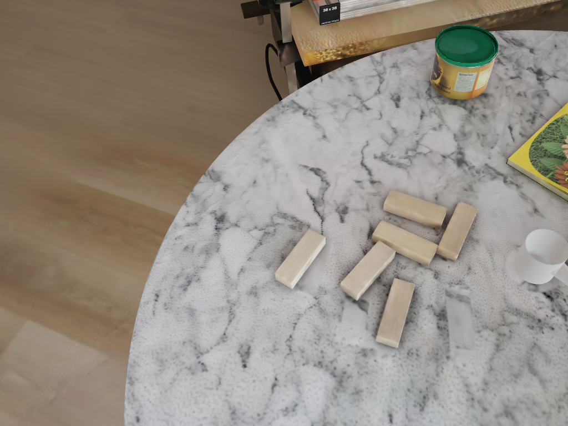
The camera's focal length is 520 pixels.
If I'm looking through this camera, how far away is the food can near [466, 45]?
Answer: Measured from the camera, the food can near [466, 45] is 29.3 in away.
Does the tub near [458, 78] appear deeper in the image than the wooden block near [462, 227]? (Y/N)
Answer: Y
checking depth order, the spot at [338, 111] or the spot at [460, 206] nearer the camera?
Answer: Comparing how far the spot at [338, 111] and the spot at [460, 206] are from the camera, the nearer is the spot at [460, 206].
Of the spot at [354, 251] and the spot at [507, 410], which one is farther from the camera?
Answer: Of the pair the spot at [507, 410] and the spot at [354, 251], the one farther out is the spot at [354, 251].
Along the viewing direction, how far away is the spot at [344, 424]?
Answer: Measured from the camera, the spot at [344, 424] is 21.0 in away.
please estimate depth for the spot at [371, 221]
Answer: The distance from the camera to the spot at [371, 221] is 26.3 in.
